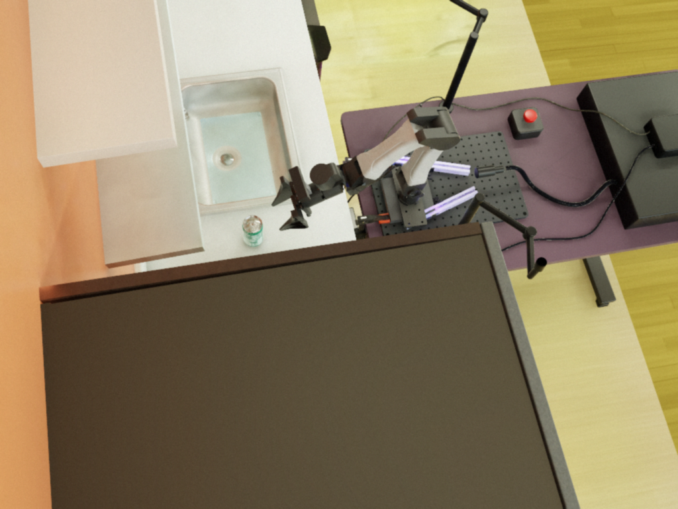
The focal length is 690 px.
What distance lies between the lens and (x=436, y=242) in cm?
98.4

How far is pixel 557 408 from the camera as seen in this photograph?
9.097ft

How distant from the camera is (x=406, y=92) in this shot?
326.2cm

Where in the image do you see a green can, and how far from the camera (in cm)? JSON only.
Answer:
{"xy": [250, 235], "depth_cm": 190.4}

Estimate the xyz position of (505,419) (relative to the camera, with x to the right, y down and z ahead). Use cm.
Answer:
(21.7, 21.5, 90.0)

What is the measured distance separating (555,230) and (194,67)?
4.057 feet

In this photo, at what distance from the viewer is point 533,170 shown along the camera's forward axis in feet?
7.15

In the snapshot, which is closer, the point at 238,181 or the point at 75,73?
the point at 75,73

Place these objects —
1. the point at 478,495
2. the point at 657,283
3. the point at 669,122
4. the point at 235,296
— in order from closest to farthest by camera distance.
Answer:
the point at 478,495, the point at 235,296, the point at 669,122, the point at 657,283

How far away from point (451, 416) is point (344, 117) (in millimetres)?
1449

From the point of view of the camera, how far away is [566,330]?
2898mm

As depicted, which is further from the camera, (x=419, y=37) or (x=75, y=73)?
(x=419, y=37)

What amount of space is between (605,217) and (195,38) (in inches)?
55.73

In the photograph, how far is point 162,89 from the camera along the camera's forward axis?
105.7cm

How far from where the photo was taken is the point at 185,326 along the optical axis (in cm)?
90.8

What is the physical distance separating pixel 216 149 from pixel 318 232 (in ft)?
1.57

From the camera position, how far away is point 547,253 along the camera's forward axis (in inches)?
81.88

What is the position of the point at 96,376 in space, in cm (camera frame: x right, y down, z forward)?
(-30.6, 15.4, 87.4)
